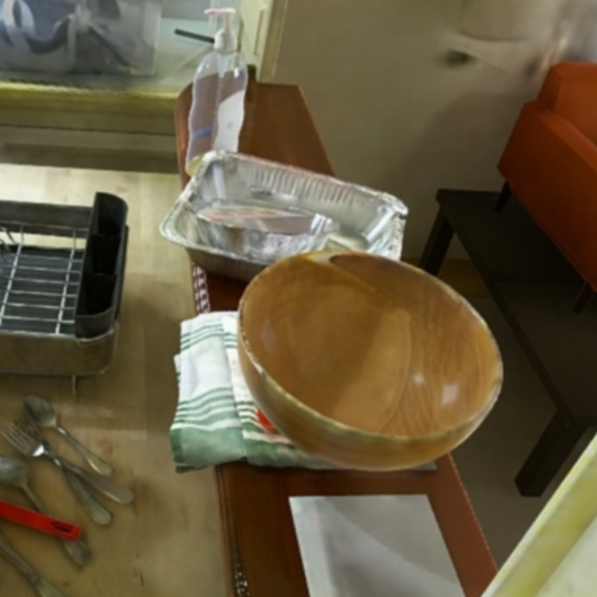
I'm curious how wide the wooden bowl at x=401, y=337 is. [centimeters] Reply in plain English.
Somewhere near 27.4 centimetres.
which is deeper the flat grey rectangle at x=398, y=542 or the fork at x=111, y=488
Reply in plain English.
The fork.
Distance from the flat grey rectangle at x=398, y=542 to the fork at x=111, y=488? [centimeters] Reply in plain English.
Straight line: 37.0 centimetres.
